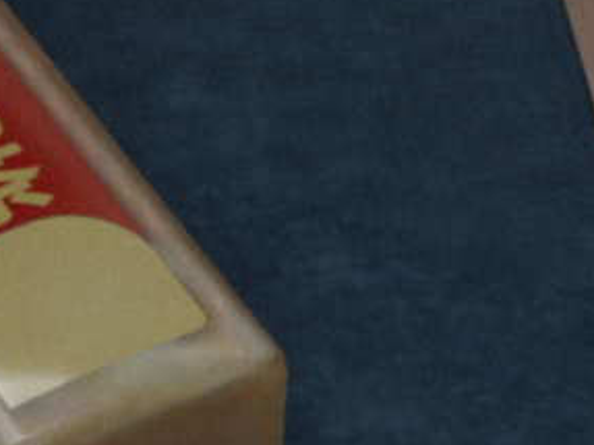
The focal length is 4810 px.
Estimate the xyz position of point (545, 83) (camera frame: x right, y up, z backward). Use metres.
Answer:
(0.048, 0.027, -0.930)

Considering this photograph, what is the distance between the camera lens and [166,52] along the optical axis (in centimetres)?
93.1

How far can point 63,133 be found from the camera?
0.86 meters

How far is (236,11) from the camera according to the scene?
94.0cm

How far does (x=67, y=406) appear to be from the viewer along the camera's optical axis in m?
0.81

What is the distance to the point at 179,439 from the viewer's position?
2.716ft

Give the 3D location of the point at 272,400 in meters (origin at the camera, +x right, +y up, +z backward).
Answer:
(-0.004, -0.031, -0.833)

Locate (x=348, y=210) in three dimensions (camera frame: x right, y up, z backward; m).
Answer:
(0.010, 0.002, -0.904)

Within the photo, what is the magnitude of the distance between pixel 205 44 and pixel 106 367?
130 millimetres

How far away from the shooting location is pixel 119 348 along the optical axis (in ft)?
2.70

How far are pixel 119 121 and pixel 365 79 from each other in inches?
1.93

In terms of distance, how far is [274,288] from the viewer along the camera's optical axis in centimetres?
89.0

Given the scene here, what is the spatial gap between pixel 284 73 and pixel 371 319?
0.216 ft

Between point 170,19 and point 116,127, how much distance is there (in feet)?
0.10

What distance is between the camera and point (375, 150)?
0.92 meters

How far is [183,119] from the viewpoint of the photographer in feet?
3.02

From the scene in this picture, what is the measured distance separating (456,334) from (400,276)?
0.68 inches

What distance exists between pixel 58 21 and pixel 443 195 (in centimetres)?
8.6
